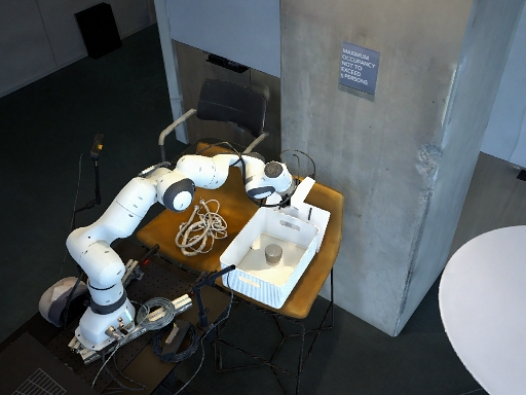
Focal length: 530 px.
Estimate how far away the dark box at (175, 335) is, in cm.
197.4
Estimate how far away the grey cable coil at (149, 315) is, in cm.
186.8
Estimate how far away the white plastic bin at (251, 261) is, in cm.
225.4
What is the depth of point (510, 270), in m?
1.85
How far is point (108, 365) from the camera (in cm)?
186.5
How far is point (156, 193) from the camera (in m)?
1.76
